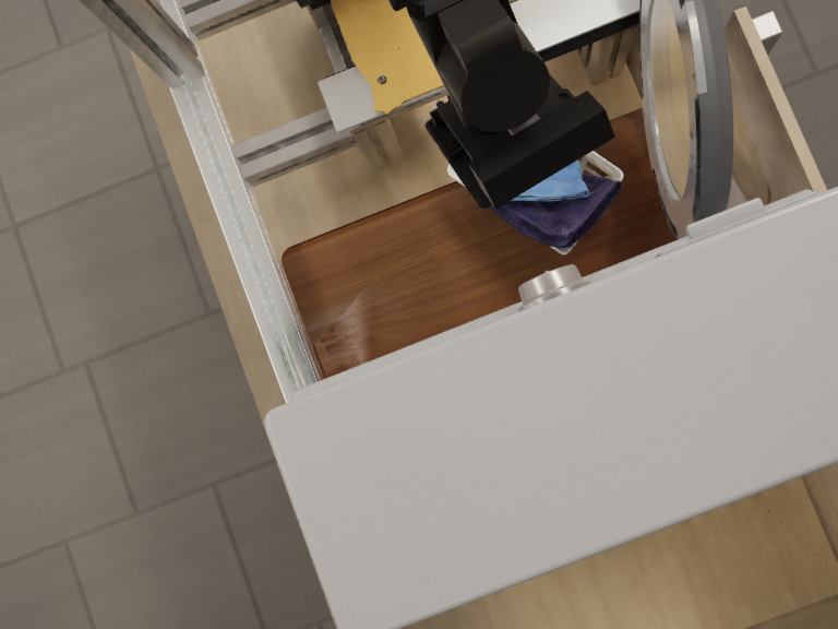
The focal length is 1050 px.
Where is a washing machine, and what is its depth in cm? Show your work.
Position in the image: (489, 452)
Edges: (546, 300), (637, 539)
Apparent span = √((637 − 546)² + (539 − 300)²) = 256 px
True span ≈ 14.3 cm
Depth = focal length × true span ÷ apparent span = 1050 × 14.3 ÷ 256 = 58.7 cm
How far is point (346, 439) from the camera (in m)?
0.607
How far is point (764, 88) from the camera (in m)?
0.810
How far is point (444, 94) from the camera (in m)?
1.062
